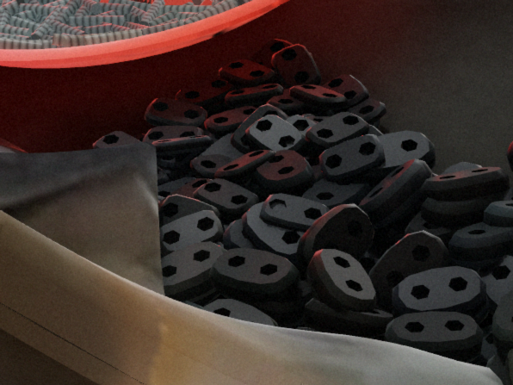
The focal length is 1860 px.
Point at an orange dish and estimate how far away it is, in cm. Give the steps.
Location: (219, 27)
Edge pixels: (7, 66), (259, 17)
Apparent span = sqrt((259 - 7)^2 + (66 - 17)^2) = 257 px
Real span ≈ 7.5 cm
Depth = focal length * real span / apparent span = 1860 * 7.5 / 257 = 54.3 cm
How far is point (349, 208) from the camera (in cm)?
44.4
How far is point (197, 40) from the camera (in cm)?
52.6
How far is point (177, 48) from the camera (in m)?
0.529
